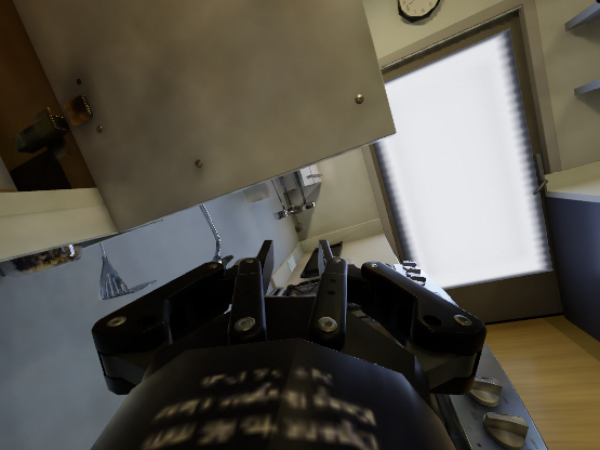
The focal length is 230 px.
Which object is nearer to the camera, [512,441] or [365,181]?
[512,441]

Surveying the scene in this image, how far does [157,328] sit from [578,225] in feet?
6.463

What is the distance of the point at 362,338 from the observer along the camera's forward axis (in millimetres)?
76

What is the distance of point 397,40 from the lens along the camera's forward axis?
56.98 inches

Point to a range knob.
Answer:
(511,433)

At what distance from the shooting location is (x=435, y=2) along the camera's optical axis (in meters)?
1.345

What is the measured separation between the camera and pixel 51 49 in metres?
0.228

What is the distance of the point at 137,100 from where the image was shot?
0.730 ft

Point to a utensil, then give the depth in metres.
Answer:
[107,266], 0.411 metres

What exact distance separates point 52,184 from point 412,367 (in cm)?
39.3

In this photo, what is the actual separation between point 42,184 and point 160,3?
245 millimetres

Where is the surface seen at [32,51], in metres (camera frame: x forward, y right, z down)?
(0.243, -0.275, -0.178)

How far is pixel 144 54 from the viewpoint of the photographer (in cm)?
21.3

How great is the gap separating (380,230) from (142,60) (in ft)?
5.446

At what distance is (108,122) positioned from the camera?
232 millimetres

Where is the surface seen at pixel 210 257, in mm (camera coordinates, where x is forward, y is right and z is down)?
(836, -321, 122)

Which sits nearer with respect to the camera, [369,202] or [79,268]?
[79,268]

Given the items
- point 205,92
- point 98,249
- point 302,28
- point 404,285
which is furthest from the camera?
point 98,249

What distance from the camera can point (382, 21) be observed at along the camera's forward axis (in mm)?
1445
